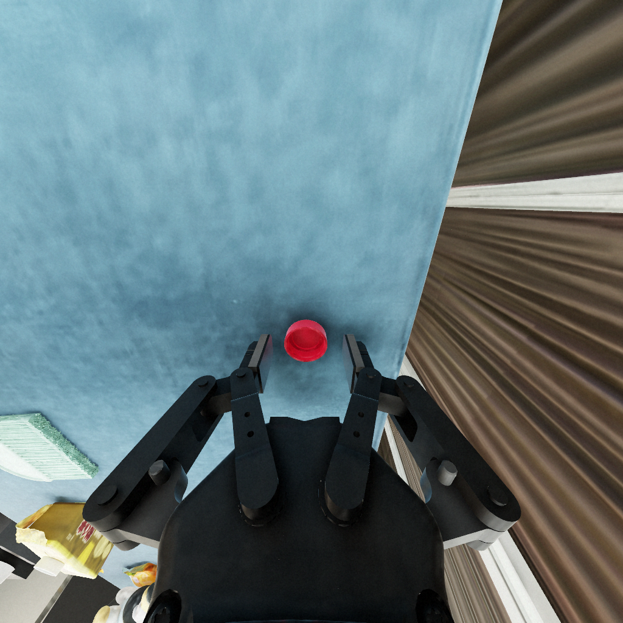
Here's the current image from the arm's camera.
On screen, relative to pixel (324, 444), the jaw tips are higher.
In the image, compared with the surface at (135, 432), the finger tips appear higher.
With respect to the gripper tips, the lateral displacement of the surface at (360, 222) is 3 cm to the right.
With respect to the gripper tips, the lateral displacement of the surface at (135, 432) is 19 cm to the left.
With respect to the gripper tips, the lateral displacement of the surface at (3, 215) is 19 cm to the left.
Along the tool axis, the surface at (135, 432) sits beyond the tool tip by 2 cm.
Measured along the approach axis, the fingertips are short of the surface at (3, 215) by 2 cm.
